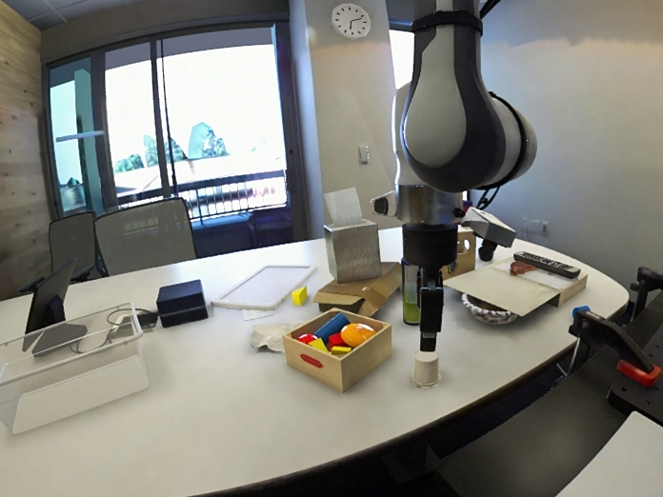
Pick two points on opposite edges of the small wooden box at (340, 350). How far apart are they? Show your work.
True size: about 17.1 cm
Edges: (284, 334), (381, 363)
Size in pixels = sqrt((381 - 284)^2 + (363 - 334)^2) = 101 px
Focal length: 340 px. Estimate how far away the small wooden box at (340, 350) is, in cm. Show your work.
Distance from the camera = focal length * true size / size in pixels = 340 * 17.1 / 101 = 57.6 cm
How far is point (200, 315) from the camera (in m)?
0.79
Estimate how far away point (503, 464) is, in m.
0.18
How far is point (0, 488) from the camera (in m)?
0.27
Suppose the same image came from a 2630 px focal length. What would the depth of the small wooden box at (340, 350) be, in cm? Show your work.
Distance from the camera = focal length * true size / size in pixels = 2630 * 17.1 / 101 = 445.3 cm
